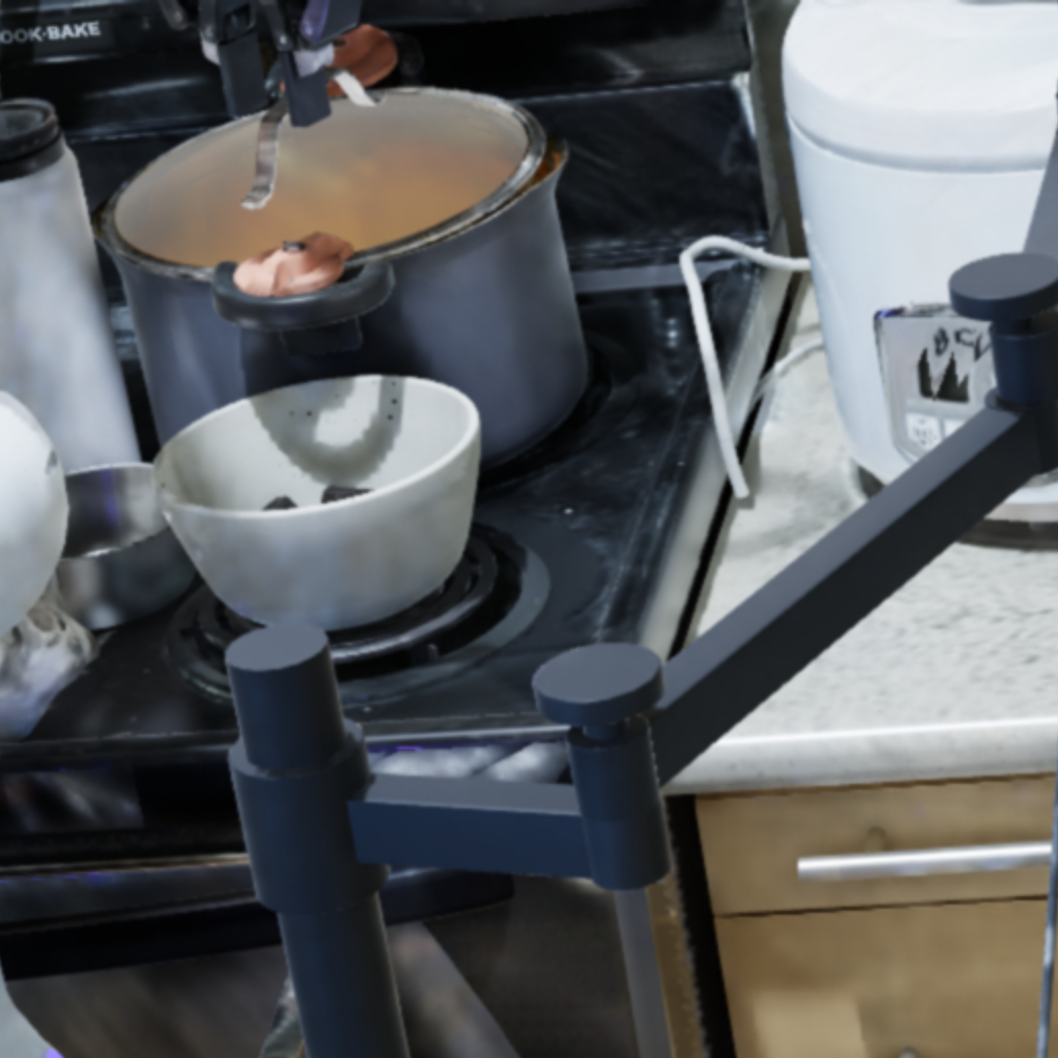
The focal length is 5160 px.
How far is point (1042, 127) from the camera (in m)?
2.391
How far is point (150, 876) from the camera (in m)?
2.360
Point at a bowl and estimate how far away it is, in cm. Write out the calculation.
Position in the image: (217, 461)
Opposite edges: (160, 503), (472, 503)
Span in the image = 472 − 160 = 312 px
Real span ≈ 14.5 cm
Depth = focal length × real span ÷ span in the image = 5160 × 14.5 ÷ 312 = 239.8 cm
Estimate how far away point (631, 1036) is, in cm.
235.2
